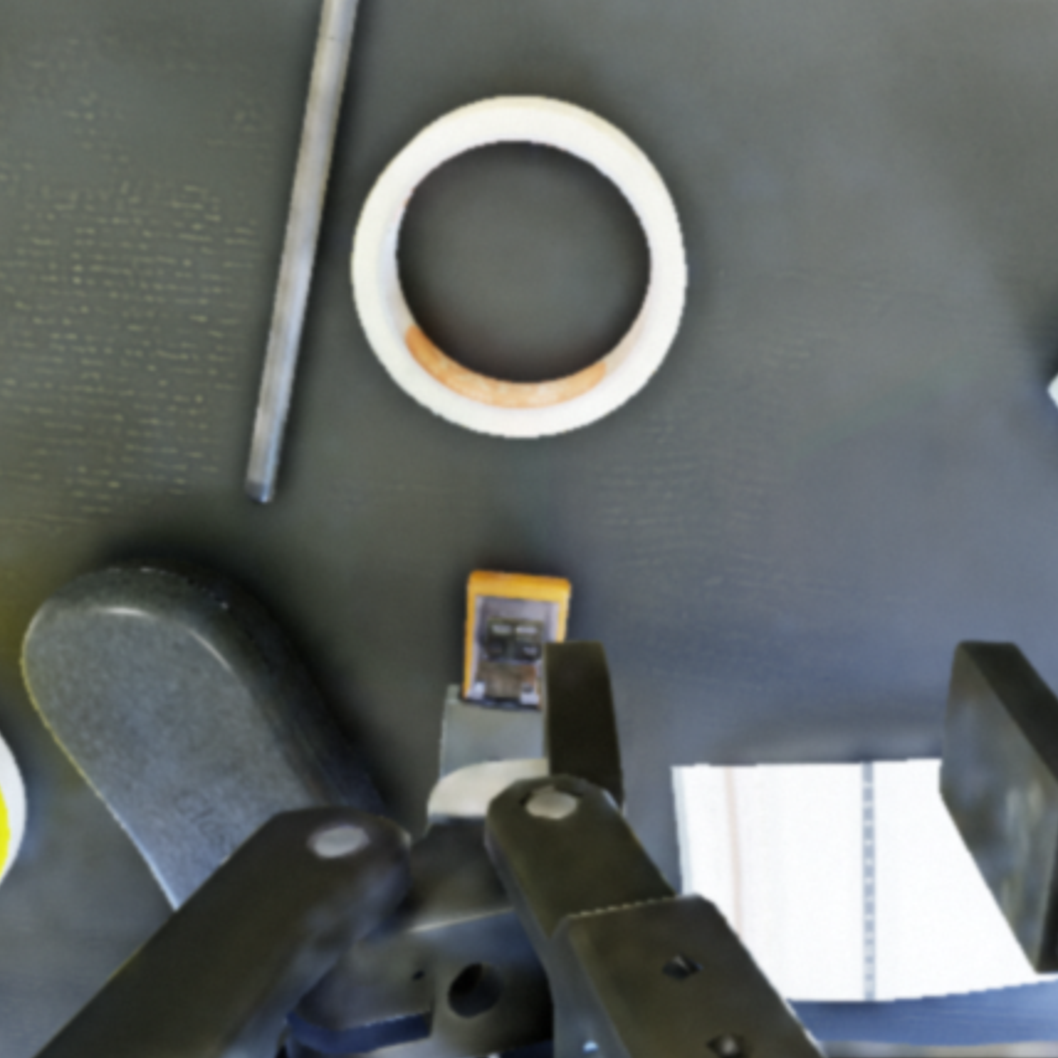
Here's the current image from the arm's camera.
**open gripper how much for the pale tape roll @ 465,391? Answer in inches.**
Close to 3.7 inches.

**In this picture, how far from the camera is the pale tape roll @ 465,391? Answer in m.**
Estimated at 0.411 meters.

